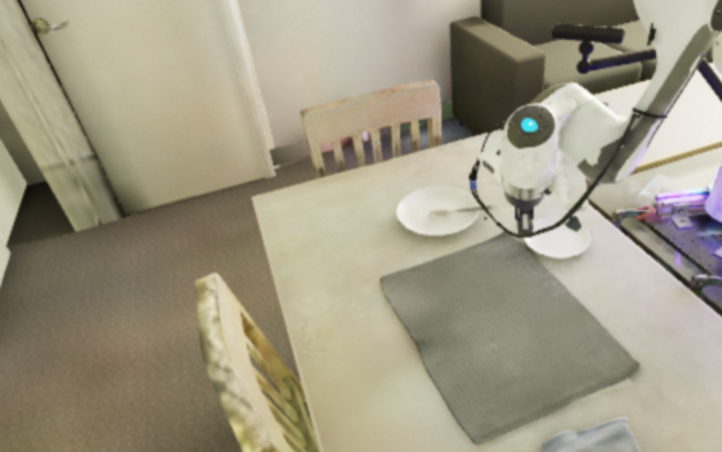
1. In this picture, how far from the camera is the large white plate located at [426, 201]?
(A) 856 millimeters (B) 1366 millimeters (C) 2180 millimeters (D) 536 millimeters
(B)
2. By what amount is pixel [255, 227] deeper than pixel [662, 331]?
(A) 1011 millimeters (B) 2958 millimeters (C) 1729 millimeters (D) 591 millimeters
(C)
3. What's the difference between how far pixel [616, 293] is and how far the chair located at [270, 438] is from the camera?
(A) 632 millimeters (B) 290 millimeters
(B)
4. Need the farther of pixel [548, 429] and the dark table mat located at [472, 314] from the camera.
(A) the dark table mat located at [472, 314] (B) pixel [548, 429]
(A)
